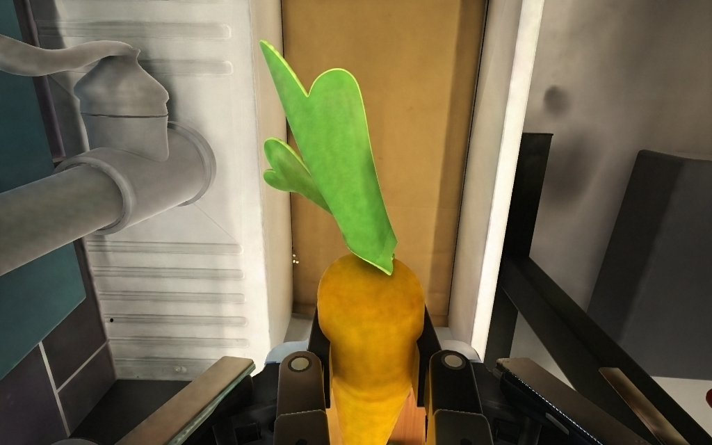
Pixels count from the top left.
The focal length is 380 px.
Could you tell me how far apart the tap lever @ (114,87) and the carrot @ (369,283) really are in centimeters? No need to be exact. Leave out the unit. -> 14
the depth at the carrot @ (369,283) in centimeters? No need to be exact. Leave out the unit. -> 11
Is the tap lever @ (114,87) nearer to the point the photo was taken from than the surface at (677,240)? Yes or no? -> Yes.
